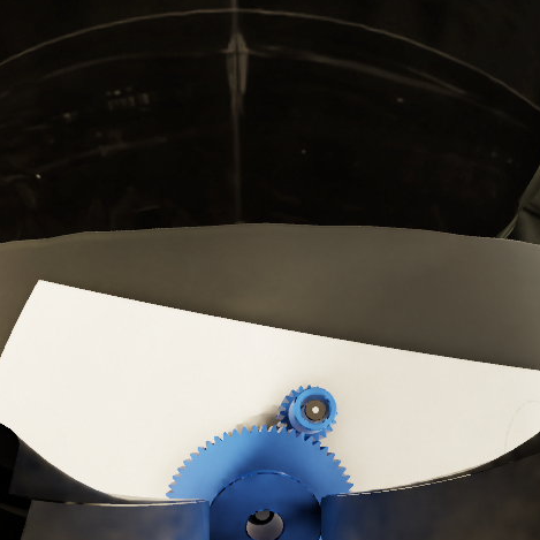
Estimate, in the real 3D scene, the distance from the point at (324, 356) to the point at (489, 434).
approx. 9.8cm

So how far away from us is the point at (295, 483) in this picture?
approx. 7.0cm

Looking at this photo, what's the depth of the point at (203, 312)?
approx. 14.3cm

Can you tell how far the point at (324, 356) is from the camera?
approx. 12.8cm

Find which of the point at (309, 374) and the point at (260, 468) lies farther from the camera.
the point at (309, 374)

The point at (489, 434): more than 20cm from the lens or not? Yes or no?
no

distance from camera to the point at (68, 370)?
approx. 11.1cm

